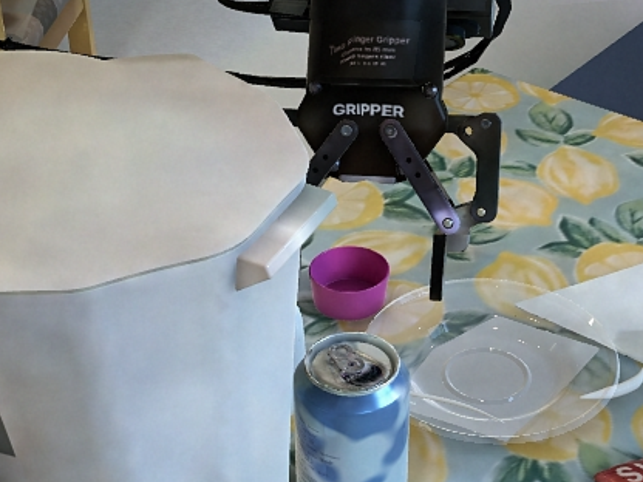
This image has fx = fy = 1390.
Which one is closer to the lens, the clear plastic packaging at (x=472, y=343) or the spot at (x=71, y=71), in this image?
The spot at (x=71, y=71)
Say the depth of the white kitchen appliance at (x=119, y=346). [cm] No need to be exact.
57 centimetres
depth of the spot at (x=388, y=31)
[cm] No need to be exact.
74 centimetres
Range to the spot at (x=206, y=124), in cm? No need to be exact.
63 centimetres
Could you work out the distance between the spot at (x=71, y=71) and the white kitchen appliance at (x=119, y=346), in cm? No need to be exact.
16 centimetres
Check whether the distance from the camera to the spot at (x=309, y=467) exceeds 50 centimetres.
Yes
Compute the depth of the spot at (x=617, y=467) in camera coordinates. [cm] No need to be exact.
87 centimetres
